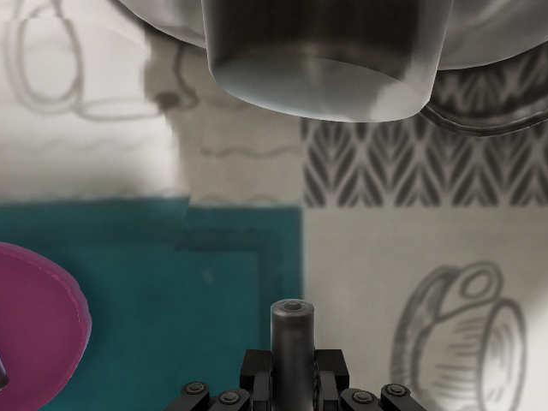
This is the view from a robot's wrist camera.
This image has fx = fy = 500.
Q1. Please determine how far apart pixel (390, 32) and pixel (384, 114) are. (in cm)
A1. roughly 2.9 centimetres

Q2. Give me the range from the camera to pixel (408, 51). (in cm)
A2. 9.3 centimetres from the camera.

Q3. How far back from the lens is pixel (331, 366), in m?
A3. I'd estimate 0.141 metres.

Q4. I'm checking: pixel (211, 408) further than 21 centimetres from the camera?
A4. No

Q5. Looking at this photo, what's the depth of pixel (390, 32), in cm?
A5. Close to 9.0 centimetres.

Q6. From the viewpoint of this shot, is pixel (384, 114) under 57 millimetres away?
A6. No

